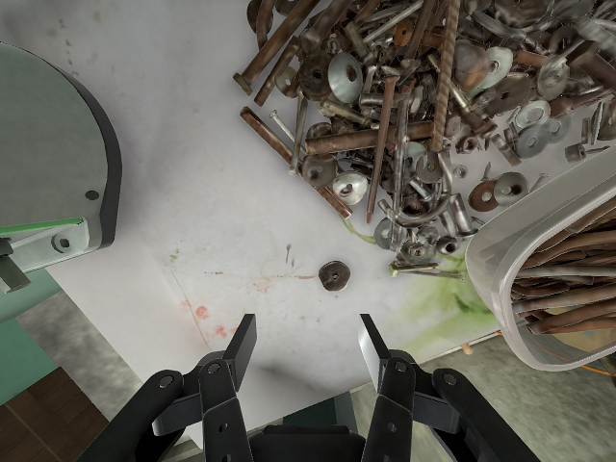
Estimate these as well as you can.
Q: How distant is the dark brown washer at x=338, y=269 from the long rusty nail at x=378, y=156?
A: It comes to 11.0 cm.
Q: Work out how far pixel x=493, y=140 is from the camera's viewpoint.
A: The camera is 16.7 cm from pixel x=493, y=140.
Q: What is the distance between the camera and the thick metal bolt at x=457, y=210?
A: It's roughly 17.2 cm from the lens.
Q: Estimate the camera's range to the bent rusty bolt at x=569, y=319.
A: 14.5 cm.
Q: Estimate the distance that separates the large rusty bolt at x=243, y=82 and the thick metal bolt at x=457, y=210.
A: ~21.3 cm
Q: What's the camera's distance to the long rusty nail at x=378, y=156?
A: It's 15.1 cm away.
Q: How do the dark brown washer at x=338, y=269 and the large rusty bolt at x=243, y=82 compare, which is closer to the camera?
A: Looks like the large rusty bolt.
